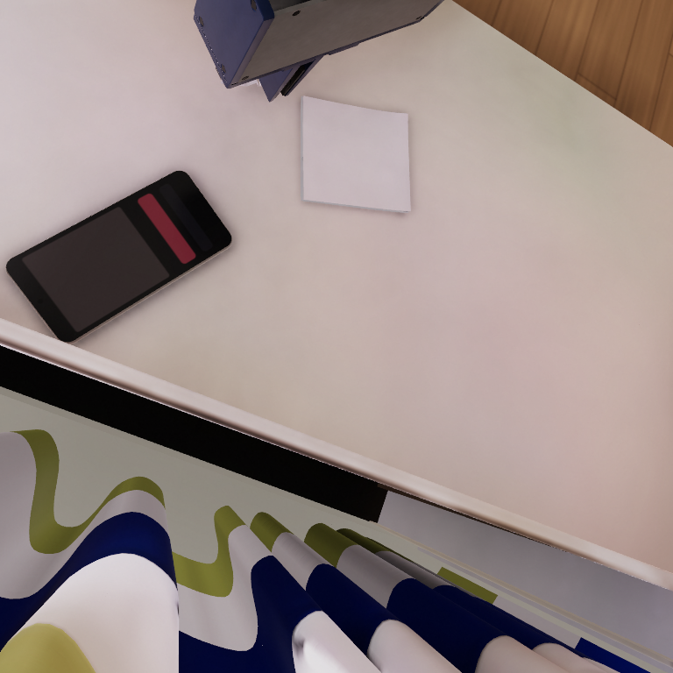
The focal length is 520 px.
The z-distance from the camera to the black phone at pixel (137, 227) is 16.0 in.
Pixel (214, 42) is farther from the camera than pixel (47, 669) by 4.7 in.
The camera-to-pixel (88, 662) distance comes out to 7.9 in.
